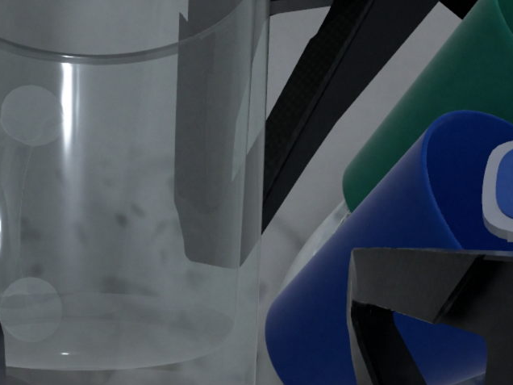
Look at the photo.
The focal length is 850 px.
Q: lateral delta fingertips to the water dispenser at column 502, row 216
Report lengths in centimetres.
A: right by 10.5 centimetres
Q: how much further forward from the jaw tips to the point at column 343, row 236
Report lengths in centimetres.
A: 12.3 centimetres
Q: Does the ray from the fingers go within 5 centimetres of the point at column 343, row 236? Reply YES or NO.
A: NO
Q: Which side of the fingers is the point at column 498, row 222 on, and how far over in centimetres?
A: right by 10.3 centimetres
Q: if the hand moves 3 centimetres straight ahead, does it still fall short of the water dispenser at column 502, row 216
Reply YES or NO.
A: YES
